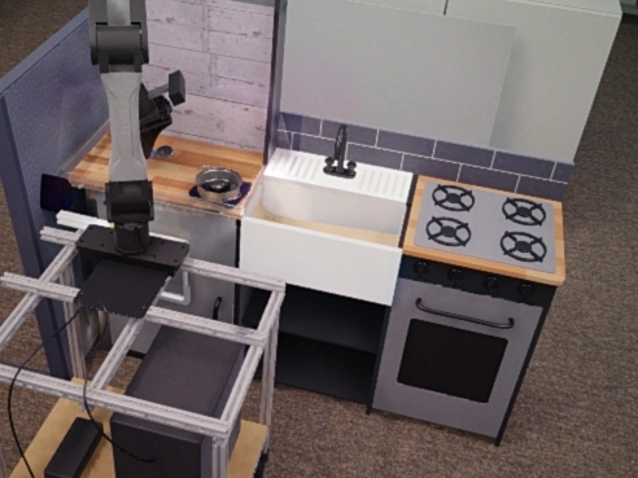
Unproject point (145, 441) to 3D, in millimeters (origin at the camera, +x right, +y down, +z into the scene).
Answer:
(-277, 323, 1236)

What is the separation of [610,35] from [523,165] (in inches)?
25.68

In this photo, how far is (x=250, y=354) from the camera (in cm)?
128.1

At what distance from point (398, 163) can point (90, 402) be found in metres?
0.87

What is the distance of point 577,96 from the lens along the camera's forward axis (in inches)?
85.94

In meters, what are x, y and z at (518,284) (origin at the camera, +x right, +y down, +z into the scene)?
(0.383, 0.087, 1.517)

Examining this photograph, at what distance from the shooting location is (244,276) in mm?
1399

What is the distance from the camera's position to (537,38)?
211.0 centimetres

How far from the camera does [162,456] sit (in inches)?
49.23

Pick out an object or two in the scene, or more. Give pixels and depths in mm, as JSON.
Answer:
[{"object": "oven door", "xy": [473, 375], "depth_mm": 1688}, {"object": "silver metal pot", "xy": [232, 175], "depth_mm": 1607}]

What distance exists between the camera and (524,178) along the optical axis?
65.84 inches

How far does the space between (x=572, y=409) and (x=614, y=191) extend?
1.06 metres

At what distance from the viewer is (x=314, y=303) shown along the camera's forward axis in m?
1.83

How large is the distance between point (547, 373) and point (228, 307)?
0.85 metres

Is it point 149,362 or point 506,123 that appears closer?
point 149,362

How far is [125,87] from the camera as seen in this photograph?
1227mm

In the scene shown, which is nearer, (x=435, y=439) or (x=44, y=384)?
(x=44, y=384)

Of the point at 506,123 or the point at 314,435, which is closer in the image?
the point at 314,435
